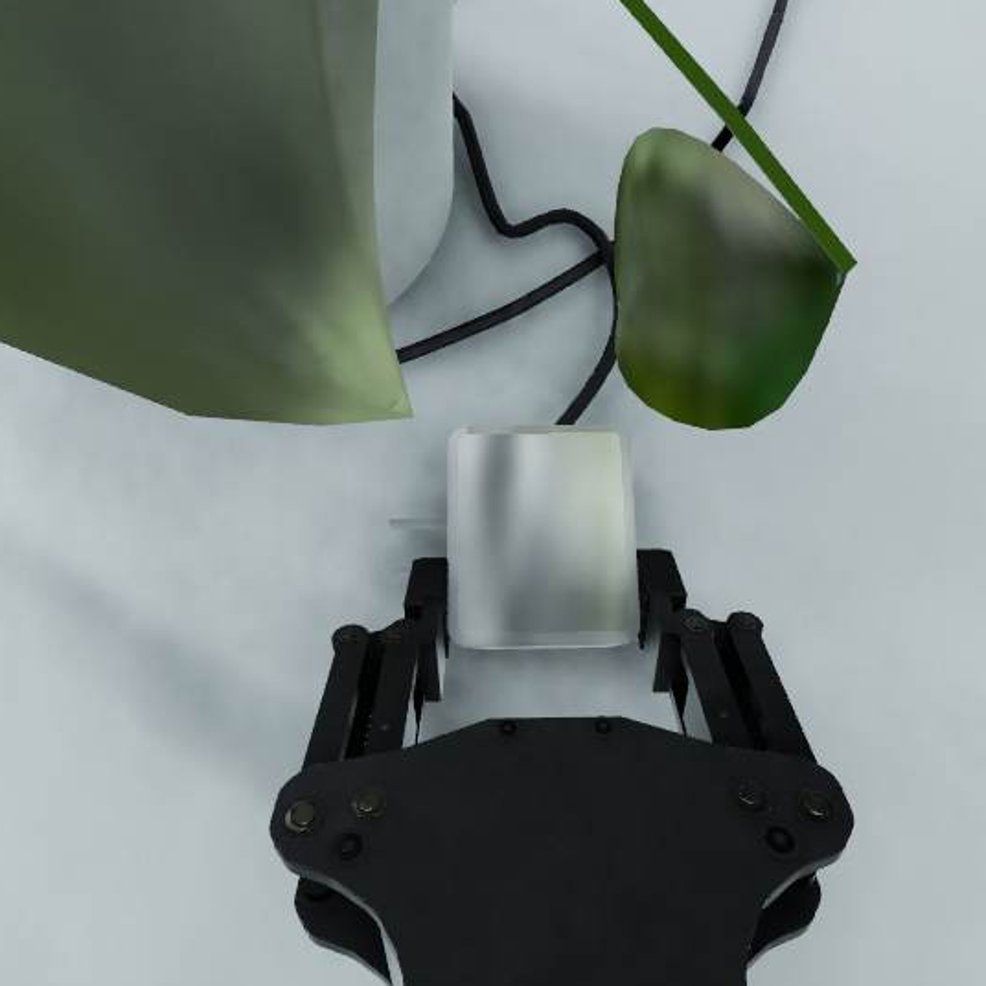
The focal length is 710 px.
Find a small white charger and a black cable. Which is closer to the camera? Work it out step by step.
Small white charger: pixel (512, 543), depth: about 16.9 cm
Black cable: pixel (582, 221), depth: about 21.8 cm
Comparison: 16.9 < 21.8
Closer to the camera: small white charger
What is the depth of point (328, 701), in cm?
13.4
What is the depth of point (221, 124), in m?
0.029
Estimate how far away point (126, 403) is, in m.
0.213
